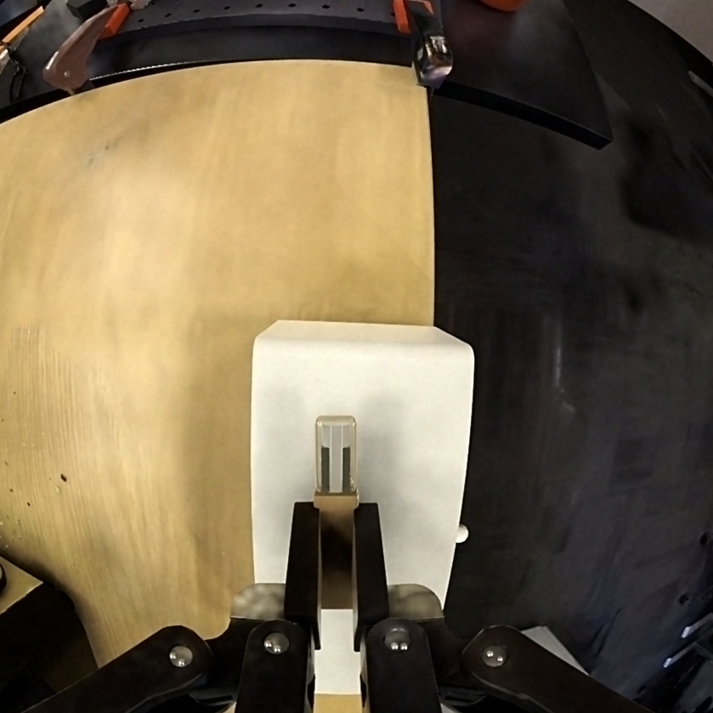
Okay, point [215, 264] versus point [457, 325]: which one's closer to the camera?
point [215, 264]

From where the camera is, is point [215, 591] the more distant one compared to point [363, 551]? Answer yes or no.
yes

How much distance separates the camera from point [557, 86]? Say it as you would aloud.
two hundred two millimetres

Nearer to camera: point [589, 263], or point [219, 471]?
point [219, 471]

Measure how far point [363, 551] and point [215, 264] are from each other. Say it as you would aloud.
one hundred forty-nine millimetres

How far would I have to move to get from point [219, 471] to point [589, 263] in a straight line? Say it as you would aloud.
one thousand two hundred nineteen millimetres

